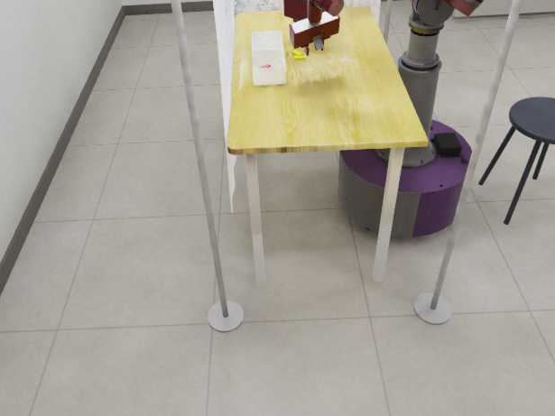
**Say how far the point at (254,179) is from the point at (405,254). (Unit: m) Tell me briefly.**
About 0.85 m.

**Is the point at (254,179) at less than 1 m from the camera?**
No

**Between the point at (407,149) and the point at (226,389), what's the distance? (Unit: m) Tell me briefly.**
About 1.16 m, straight-line.

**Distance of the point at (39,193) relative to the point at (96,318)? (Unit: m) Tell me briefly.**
Roughly 0.82 m.

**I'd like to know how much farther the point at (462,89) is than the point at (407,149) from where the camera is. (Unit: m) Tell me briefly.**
Approximately 1.02 m.

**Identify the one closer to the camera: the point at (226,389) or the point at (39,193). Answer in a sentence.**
The point at (226,389) is nearer the lens.

